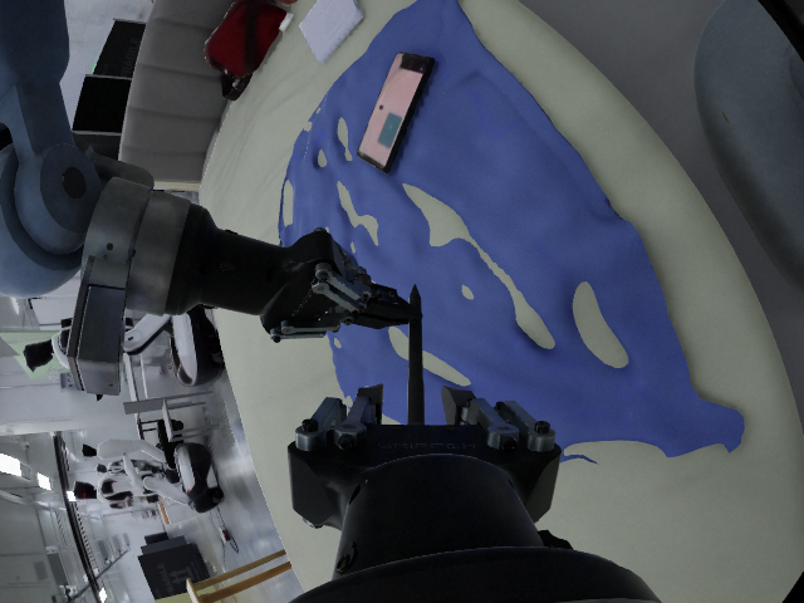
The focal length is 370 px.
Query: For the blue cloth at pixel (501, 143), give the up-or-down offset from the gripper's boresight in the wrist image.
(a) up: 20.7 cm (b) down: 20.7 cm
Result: (a)
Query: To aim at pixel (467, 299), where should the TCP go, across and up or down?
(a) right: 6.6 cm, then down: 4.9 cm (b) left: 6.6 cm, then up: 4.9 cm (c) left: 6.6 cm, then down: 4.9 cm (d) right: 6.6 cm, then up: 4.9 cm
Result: (d)
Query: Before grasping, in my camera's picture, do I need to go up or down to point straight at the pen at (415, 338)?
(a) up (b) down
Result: (a)
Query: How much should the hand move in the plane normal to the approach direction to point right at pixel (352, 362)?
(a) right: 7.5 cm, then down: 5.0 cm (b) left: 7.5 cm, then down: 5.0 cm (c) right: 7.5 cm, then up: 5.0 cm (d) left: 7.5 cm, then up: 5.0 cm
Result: (b)
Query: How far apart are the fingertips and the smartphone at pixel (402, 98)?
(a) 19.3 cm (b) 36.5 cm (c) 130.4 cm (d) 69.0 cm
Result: (b)
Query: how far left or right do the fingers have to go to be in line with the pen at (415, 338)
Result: right: 0.5 cm
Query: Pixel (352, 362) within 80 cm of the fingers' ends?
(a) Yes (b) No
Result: (a)
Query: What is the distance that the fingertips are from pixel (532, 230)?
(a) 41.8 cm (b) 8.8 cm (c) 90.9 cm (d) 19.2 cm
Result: (d)
